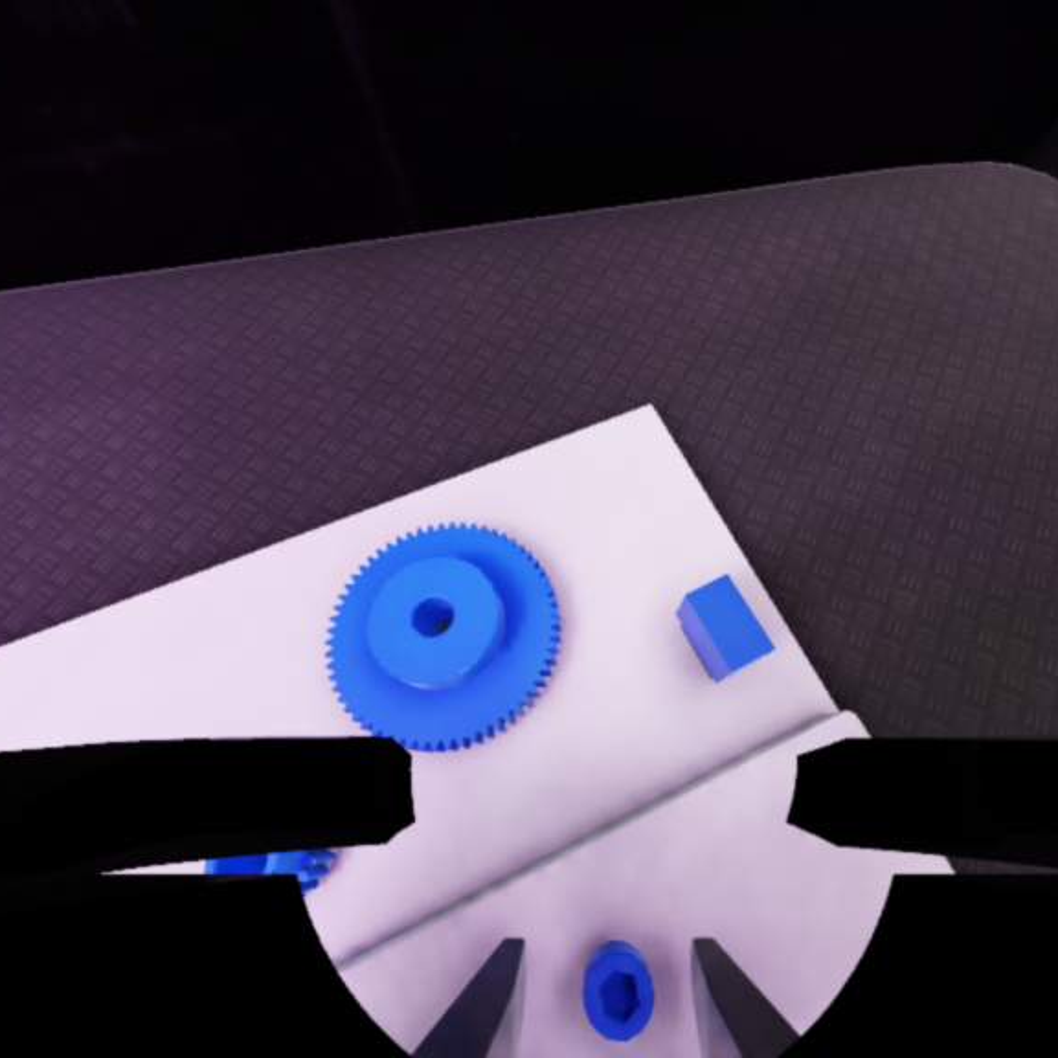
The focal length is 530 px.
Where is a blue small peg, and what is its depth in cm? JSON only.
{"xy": [621, 990], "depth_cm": 10.0}
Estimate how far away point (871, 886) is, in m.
0.115
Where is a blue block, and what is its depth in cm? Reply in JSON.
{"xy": [717, 636], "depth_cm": 12.5}
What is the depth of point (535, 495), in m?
0.172
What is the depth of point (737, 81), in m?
0.596
